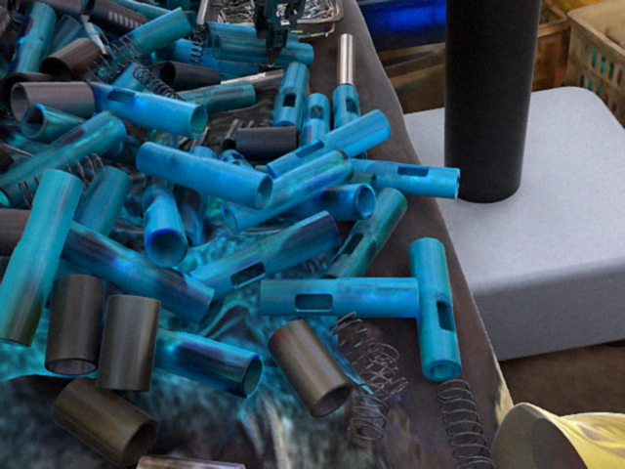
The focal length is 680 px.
Out of the spot at pixel <621, 74> and the blue sleeve located at <437, 284>, which is closer in?
Options: the blue sleeve located at <437, 284> | the spot at pixel <621, 74>
Answer: the blue sleeve located at <437, 284>
The spot at pixel <147, 459> is less than 30 centimetres from camera, true?
Options: Yes | No
Answer: No
What is the distance between the camera and the spot at pixel <418, 221>?
Options: 37.3 centimetres | 61.7 centimetres
Answer: 61.7 centimetres
which is nearer, the spot at pixel <623, 86> or the spot at pixel <468, 106>
Options: the spot at pixel <468, 106> | the spot at pixel <623, 86>
Answer: the spot at pixel <468, 106>
Quick one: depth of the spot at pixel <83, 83>?
Options: 33.7 centimetres | 59.4 centimetres
Answer: 59.4 centimetres
Is the spot at pixel <579, 63> at less than 70 centimetres from the camera?
Options: Yes | No
Answer: No
Between the blue sleeve located at <437, 284> and the spot at pixel <579, 63>, how far is it?
Options: 111.5 centimetres | 185.8 centimetres | 309.4 centimetres | 67.0 centimetres
Answer: 111.5 centimetres
